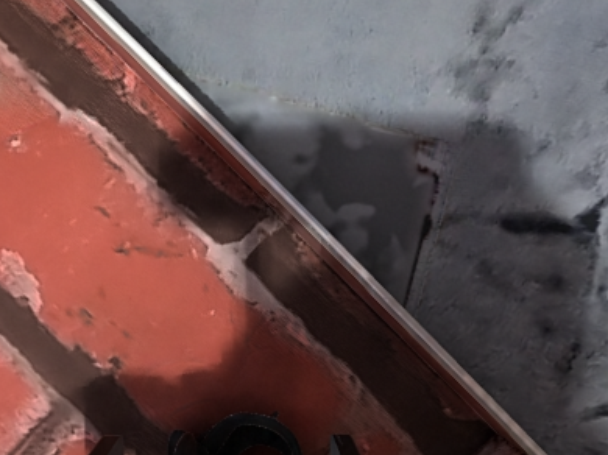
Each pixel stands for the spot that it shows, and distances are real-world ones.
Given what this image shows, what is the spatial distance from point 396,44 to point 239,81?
0.06m

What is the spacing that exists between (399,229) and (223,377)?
3.44 inches

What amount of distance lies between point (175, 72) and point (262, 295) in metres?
0.09

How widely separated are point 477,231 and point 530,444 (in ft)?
0.25

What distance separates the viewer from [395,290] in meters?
0.18

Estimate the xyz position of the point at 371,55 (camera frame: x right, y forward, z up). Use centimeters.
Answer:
(2.3, 17.5, 6.2)

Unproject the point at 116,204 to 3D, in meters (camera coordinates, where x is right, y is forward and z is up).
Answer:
(-0.071, 0.160, 0.008)

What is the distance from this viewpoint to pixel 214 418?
0.529 ft

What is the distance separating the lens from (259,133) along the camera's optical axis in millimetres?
170

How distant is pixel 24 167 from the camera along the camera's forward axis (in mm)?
157

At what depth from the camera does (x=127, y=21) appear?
0.540 ft

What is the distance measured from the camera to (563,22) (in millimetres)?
184

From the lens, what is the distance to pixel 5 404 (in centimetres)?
15.2

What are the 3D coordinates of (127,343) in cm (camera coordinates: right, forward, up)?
(-6.8, 15.9, -4.4)

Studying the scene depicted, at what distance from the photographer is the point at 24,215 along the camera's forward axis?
15.6cm

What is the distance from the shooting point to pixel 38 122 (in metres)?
0.16

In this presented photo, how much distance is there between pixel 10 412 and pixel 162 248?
0.09m
